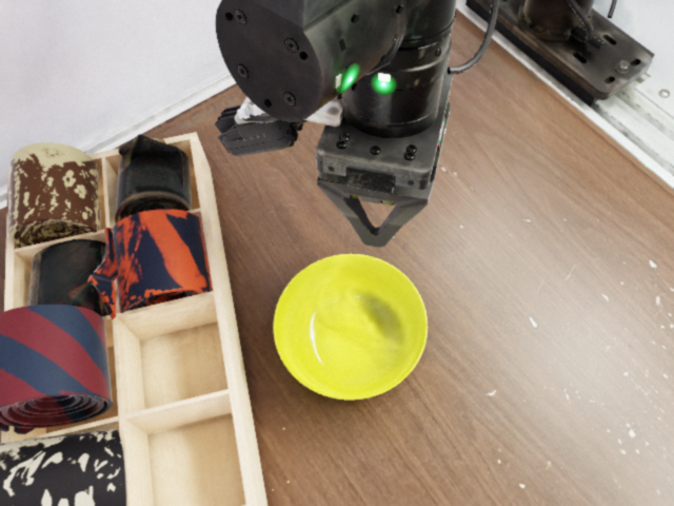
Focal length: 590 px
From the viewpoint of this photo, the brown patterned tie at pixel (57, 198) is 447 millimetres away.
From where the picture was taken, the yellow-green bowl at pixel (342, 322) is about 474 millimetres away.
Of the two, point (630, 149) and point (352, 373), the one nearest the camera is point (352, 373).
